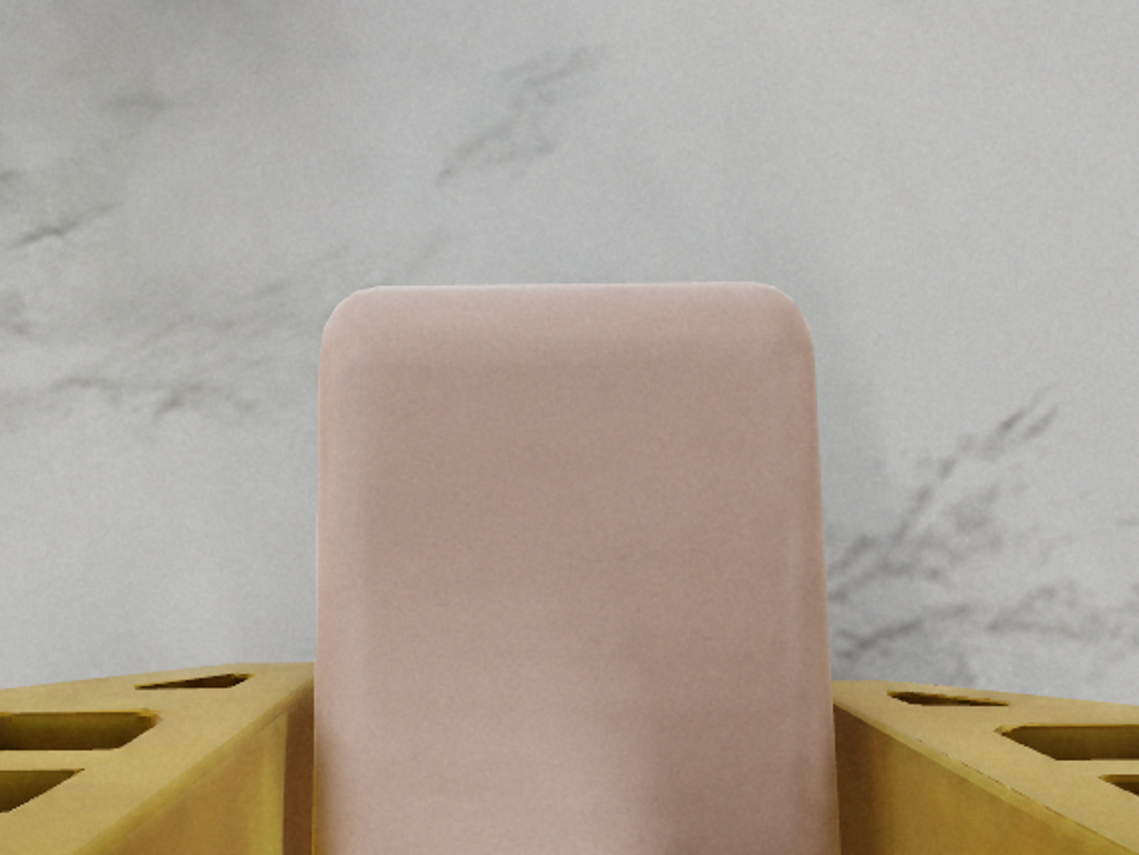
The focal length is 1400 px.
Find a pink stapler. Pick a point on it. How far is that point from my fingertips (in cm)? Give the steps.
Where the fingertips would meet: at (564, 754), depth ≈ 9.1 cm
Pink stapler: at (616, 608), depth ≈ 6.5 cm
Forward = object depth − fingertip depth = 6.5 − 9.1 = -2.6 cm
Right of the fingertips ≈ 0.2 cm
Down from the fingertips ≈ -1.2 cm
Distance = √(forward² + right² + down²) = √((-2.6)² + 0.2² + (-1.2)²) = 2.9 cm
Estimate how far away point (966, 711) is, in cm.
7.1
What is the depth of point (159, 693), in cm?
7.1
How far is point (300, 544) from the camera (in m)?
0.209
